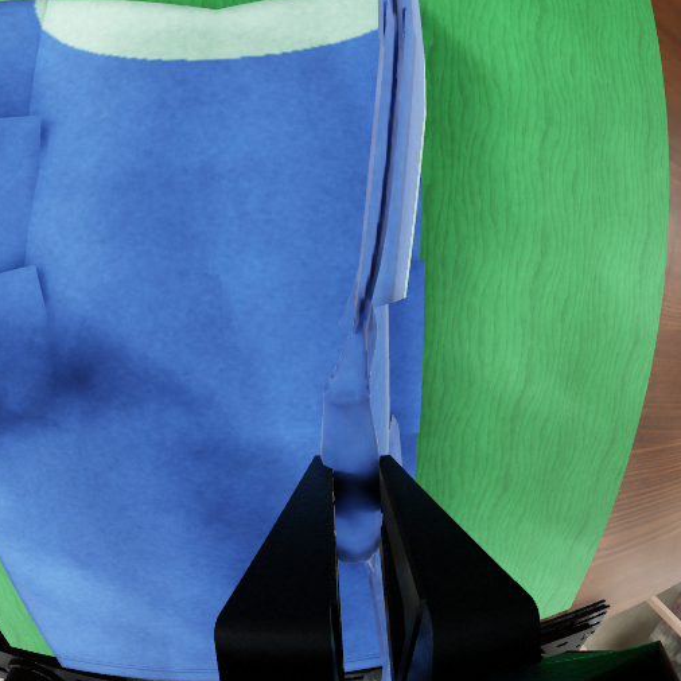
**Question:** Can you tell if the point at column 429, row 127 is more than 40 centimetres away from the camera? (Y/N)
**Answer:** N

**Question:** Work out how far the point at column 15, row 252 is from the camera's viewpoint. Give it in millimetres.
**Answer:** It's about 137 millimetres away.

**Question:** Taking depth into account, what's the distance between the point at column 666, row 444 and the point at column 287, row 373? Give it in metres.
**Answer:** Looks like 0.417 metres.

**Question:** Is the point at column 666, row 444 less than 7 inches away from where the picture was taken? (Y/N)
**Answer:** N

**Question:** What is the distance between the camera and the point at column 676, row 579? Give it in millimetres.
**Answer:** About 459 millimetres from the camera.

